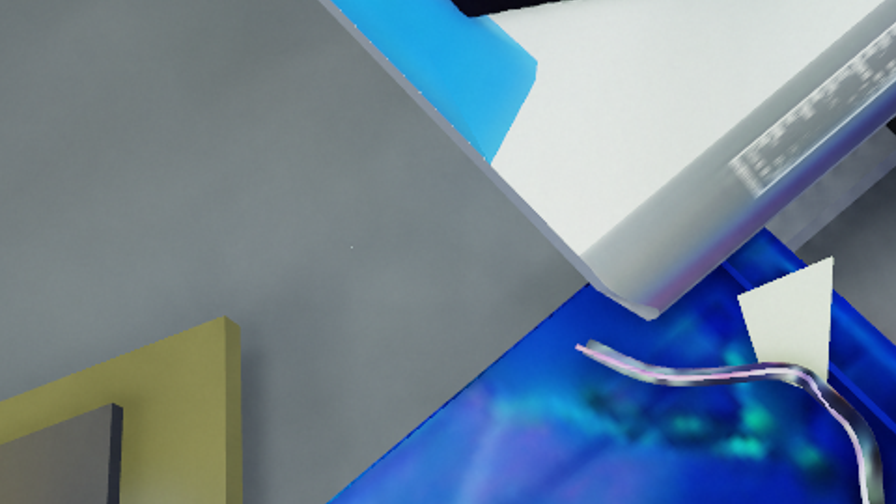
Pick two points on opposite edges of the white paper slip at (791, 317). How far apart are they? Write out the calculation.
Real size ≈ 4.6 cm
Edges: (743, 315), (830, 320)
Apparent size = sqrt((830 - 743)^2 + (320 - 315)^2) = 87 px
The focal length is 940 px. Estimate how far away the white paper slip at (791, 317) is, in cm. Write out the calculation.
Depth = focal length * real size / apparent size = 940 * 4.6 / 87 = 49.7 cm
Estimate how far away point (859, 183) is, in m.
1.192
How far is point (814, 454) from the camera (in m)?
0.478
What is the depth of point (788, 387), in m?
0.494
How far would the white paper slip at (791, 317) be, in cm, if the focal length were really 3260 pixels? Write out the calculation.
Depth = focal length * real size / apparent size = 3260 * 4.6 / 87 = 172.4 cm
